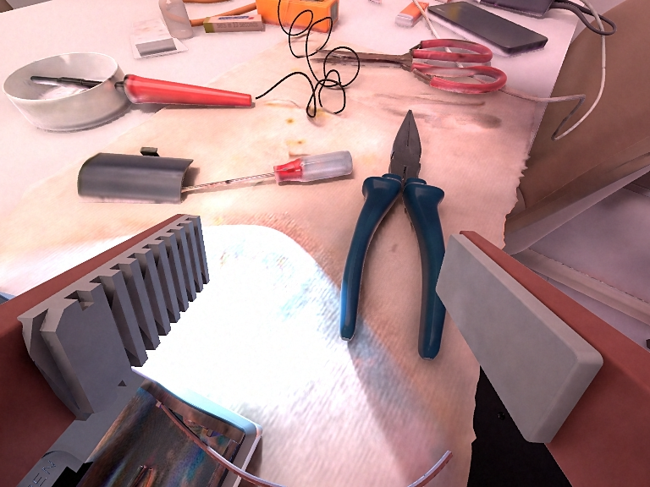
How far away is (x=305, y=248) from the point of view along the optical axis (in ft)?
0.537

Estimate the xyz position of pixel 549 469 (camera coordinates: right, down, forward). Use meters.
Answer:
(0.395, 0.398, 0.465)

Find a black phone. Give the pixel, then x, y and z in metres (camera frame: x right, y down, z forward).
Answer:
[504, 39], at (0.226, -0.258, 0.334)

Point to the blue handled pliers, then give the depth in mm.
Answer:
(415, 198), 164 mm

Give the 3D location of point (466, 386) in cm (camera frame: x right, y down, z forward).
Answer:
(6.6, 6.7, 12.4)

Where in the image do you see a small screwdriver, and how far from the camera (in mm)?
(312, 172), 186 mm

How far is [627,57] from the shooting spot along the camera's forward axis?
473mm

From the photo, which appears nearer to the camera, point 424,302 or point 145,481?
point 145,481

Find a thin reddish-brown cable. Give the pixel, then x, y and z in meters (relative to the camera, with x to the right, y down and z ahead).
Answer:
[234, 467], at (-0.026, 0.065, 0.077)

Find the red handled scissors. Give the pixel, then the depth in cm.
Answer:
[415, 69], 28.3 cm

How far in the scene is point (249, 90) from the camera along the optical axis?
0.265 m

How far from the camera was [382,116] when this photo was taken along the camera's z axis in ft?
0.803

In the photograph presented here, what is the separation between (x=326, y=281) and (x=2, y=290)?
0.581ft

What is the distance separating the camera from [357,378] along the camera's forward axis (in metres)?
0.124

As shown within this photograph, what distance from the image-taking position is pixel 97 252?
0.159 metres

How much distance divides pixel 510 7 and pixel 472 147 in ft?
1.270

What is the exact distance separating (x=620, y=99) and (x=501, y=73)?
421 mm

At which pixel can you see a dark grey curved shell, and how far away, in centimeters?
(161, 177), 18.0 centimeters

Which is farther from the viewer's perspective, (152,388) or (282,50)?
(282,50)

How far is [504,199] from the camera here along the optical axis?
19.0 centimetres

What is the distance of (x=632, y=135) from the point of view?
43.4 cm

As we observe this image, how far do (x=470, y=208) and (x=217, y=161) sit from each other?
0.190m
